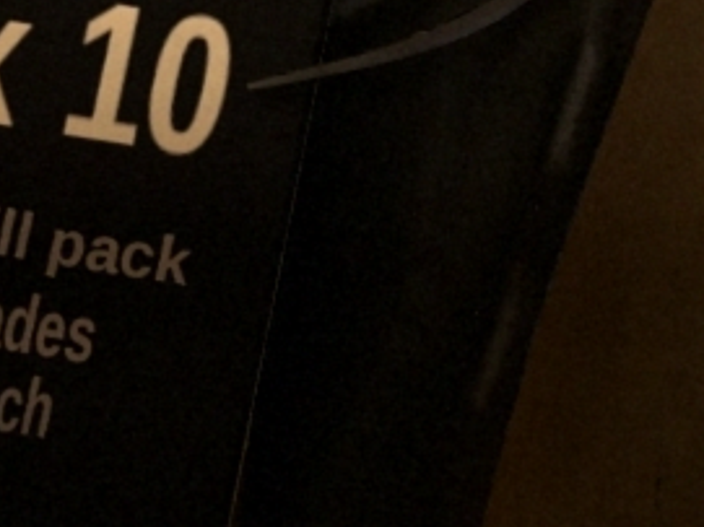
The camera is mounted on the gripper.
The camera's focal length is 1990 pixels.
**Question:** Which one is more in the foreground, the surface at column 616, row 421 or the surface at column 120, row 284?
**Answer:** the surface at column 120, row 284

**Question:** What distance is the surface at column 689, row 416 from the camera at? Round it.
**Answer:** about 16 centimeters

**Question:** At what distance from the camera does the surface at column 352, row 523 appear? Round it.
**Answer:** about 15 centimeters

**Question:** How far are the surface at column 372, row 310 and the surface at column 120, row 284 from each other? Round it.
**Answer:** about 2 centimeters

